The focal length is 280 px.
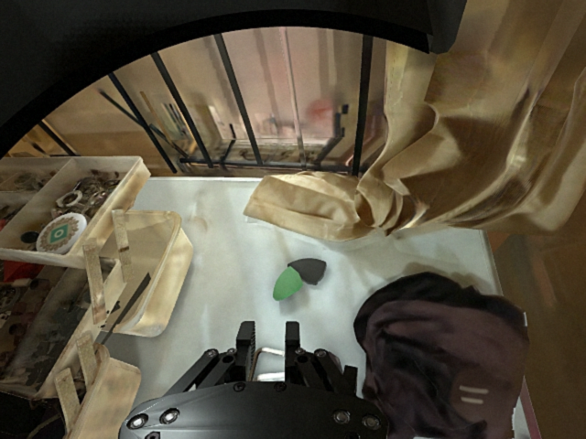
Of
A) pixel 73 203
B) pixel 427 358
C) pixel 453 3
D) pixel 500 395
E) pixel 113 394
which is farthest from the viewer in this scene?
pixel 73 203

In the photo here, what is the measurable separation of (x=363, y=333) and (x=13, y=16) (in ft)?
1.351

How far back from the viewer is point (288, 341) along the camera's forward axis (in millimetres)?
146

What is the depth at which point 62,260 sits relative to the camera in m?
0.297

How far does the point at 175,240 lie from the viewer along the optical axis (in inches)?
16.64

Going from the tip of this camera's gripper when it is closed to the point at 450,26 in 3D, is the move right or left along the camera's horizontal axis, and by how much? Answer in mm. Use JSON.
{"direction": "right", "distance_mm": 21}

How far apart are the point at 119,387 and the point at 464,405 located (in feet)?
1.257

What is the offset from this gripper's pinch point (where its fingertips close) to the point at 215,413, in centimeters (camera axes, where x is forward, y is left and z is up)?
(-6.5, 1.4, 0.0)

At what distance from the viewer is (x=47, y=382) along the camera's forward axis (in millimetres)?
276

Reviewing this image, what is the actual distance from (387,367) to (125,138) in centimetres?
66.0

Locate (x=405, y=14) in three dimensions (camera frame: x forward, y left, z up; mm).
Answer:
(14, -6, 11)

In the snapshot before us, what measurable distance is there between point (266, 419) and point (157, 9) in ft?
0.376

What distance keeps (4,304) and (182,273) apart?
211 millimetres

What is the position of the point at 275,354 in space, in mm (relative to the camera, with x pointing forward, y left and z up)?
(382, 24, -185)

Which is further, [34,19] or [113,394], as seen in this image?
[113,394]

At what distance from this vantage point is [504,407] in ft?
0.832

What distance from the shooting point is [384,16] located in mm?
14

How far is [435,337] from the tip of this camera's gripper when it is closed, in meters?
0.242

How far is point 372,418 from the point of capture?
97mm

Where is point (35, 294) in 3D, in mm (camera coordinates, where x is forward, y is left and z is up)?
(347, 321, -93)

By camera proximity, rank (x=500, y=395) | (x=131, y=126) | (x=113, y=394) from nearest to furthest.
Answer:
(x=500, y=395) < (x=113, y=394) < (x=131, y=126)

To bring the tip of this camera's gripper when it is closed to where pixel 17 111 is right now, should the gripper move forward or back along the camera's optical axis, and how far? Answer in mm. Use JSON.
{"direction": "back", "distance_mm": 151}

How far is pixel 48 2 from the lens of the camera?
14mm

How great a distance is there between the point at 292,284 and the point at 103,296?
0.238 m

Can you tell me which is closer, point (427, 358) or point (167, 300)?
point (427, 358)

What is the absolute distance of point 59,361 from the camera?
0.938ft
